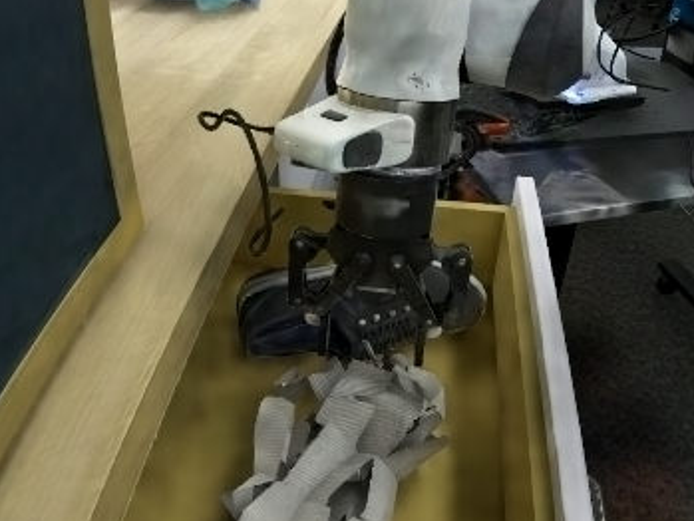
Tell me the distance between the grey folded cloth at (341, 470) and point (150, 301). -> ~18.2 cm
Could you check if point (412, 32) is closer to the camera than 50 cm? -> yep
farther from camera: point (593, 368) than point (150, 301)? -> yep
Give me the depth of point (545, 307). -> ~51.1 cm
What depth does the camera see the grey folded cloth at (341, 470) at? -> ~46.8 cm
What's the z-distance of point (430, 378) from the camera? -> ~52.1 cm
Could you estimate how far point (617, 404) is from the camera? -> ~145.9 cm
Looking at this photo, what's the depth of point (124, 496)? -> ~34.8 cm
